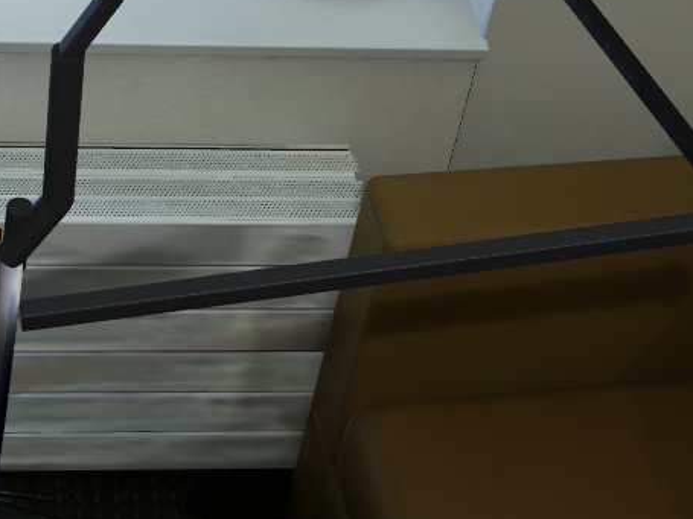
| lens-to-pixel <427, 515> distance | 3.0 meters |
| pixel <229, 408> distance from viewpoint | 3.2 meters |
| depth at pixel <507, 353> | 3.1 meters |
| sensor-to-pixel <565, 159> distance | 3.2 meters |
